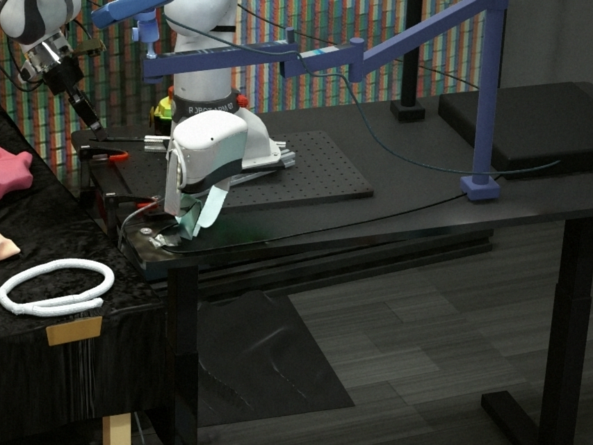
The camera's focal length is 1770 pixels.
1. Give me the depth of the white rope at (53, 306). Give it in feet.
9.7 feet.
2. how far away is point (250, 362) from the camera in this shot
Give it in feet.
14.8 feet.
3. Which one is more in the foreground, point (29, 425) or point (442, 163)?
Point (29, 425).
